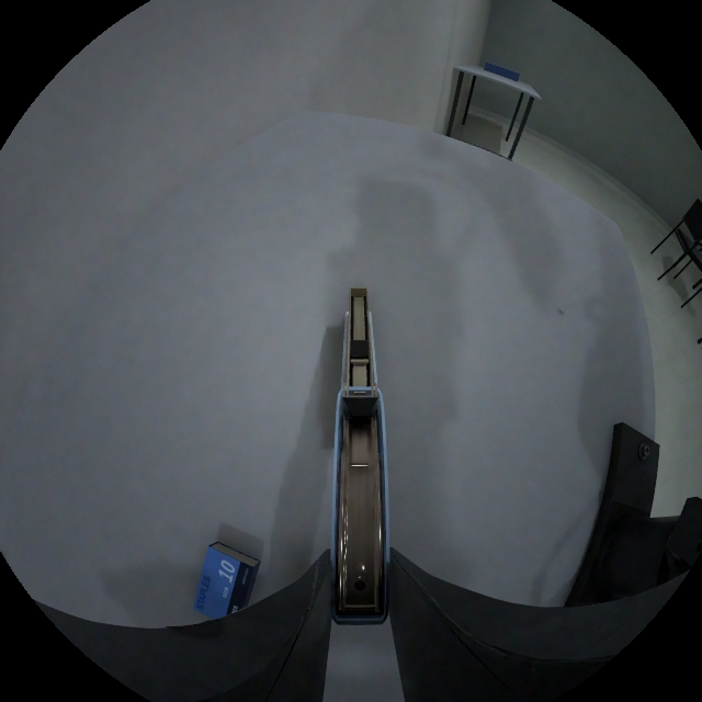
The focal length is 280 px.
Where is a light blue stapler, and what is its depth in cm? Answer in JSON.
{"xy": [354, 550], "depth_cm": 7.5}
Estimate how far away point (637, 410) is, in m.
0.156
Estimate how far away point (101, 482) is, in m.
0.131
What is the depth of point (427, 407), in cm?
16.3
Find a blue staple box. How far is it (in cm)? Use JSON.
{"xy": [224, 581], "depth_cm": 10.4}
